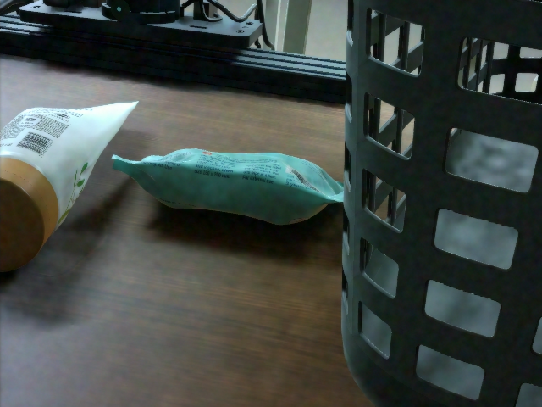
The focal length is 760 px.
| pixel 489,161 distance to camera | 17.7 inches. |
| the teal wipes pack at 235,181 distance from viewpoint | 15.2 inches. |
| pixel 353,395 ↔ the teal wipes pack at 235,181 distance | 5.4 inches. |
